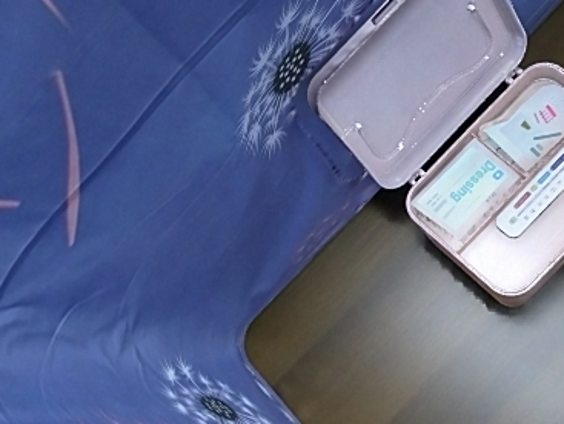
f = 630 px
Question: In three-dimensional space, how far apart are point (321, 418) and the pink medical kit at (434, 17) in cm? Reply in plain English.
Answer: The estimated distance from the pink medical kit at (434, 17) to point (321, 418) is 48.6 cm.

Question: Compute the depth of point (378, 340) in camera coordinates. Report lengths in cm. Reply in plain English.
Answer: From the lens, point (378, 340) is about 76.8 cm away.

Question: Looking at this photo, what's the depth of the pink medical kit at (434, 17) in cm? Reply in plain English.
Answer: The depth of the pink medical kit at (434, 17) is 62.8 cm.

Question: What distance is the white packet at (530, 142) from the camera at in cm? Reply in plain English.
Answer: The distance between the lens and the white packet at (530, 142) is 64.7 cm.

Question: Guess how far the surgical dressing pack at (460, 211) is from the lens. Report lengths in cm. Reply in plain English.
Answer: Seen from the camera, the surgical dressing pack at (460, 211) lies at a depth of 65.1 cm.

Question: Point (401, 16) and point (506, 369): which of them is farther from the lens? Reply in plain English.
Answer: Between point (401, 16) and point (506, 369), the object deeper in the scene is point (506, 369).

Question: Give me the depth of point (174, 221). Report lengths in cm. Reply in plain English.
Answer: The camera is separated from point (174, 221) by 54.9 cm.

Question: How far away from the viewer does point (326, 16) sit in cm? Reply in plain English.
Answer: The z-distance from the camera to point (326, 16) is 56.5 cm.

